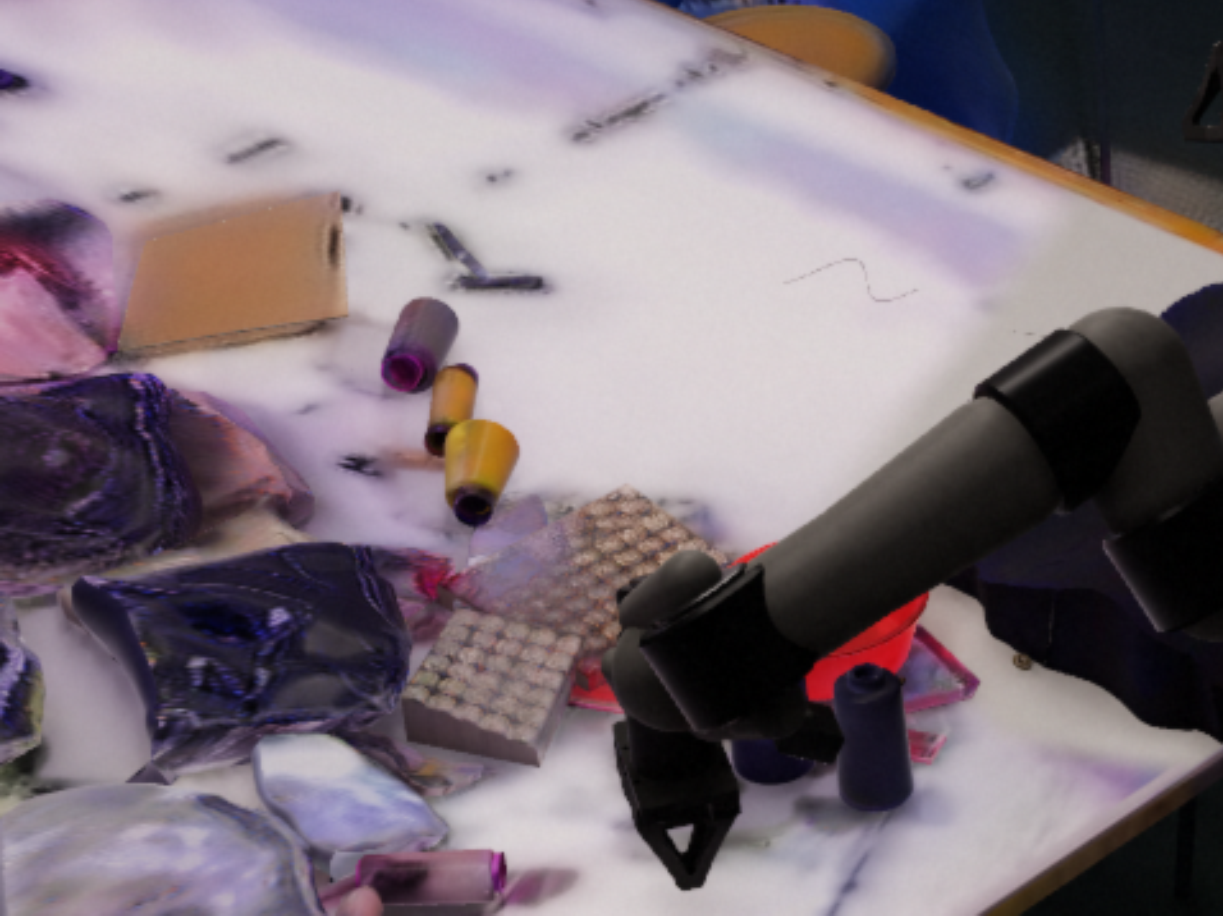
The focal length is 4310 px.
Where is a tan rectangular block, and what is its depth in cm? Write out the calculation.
Position in the image: (264, 267)
Endpoints: (133, 285), (345, 253)
Size in pixels = √((345 - 133)² + (285 - 253)²) = 214 px
Real size ≈ 17.9 cm
Distance = focal length × real size / size in pixels = 4310 × 17.9 / 214 = 360.5 cm
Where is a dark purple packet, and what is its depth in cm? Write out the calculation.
Position in the image: (308, 666)
Endpoints: (128, 680), (398, 605)
Size in pixels = √((398 - 128)² + (680 - 605)²) = 280 px
Real size ≈ 20.4 cm
Distance = focal length × real size / size in pixels = 4310 × 20.4 / 280 = 314.0 cm
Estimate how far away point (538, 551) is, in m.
3.197
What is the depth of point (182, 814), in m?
2.932
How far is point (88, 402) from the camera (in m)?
3.379
